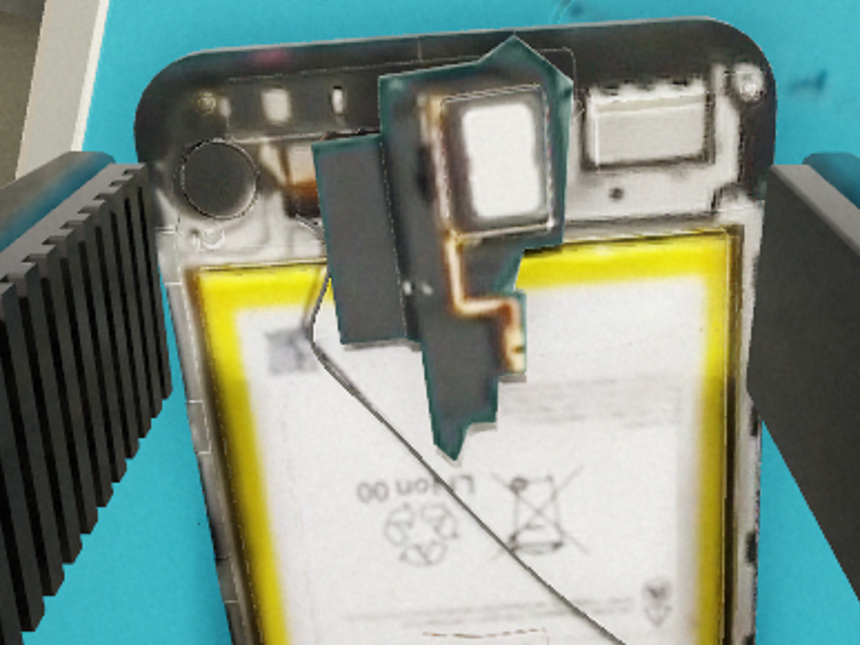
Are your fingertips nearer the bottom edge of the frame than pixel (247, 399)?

No.

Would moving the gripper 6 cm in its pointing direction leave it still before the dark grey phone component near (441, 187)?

no

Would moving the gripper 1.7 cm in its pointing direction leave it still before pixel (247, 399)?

yes

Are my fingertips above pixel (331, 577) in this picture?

Yes.

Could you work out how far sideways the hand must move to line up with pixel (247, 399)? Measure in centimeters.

2.6 cm left or so.

